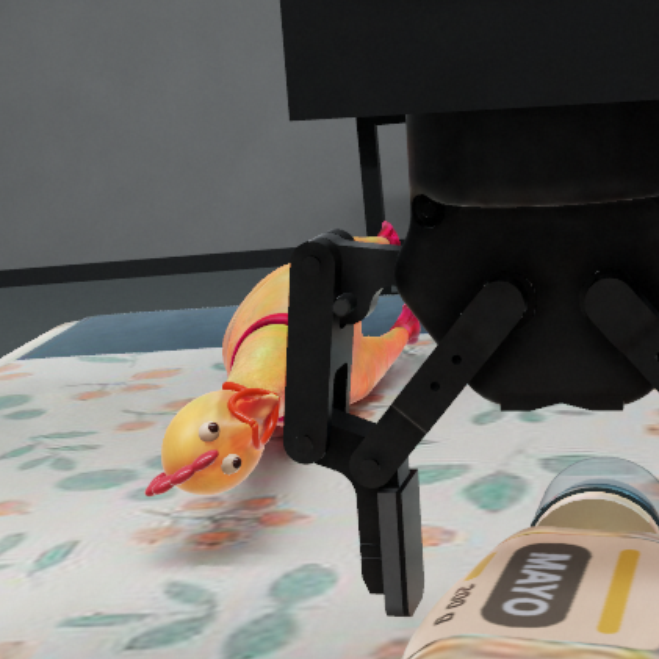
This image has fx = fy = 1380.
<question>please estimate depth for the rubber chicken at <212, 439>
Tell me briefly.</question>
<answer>Somewhere near 486 millimeters.</answer>
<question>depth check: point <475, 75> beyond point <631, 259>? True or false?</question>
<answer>False</answer>
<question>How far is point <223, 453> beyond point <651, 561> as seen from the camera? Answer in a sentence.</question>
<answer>Point <223, 453> is 141 millimeters farther back.</answer>
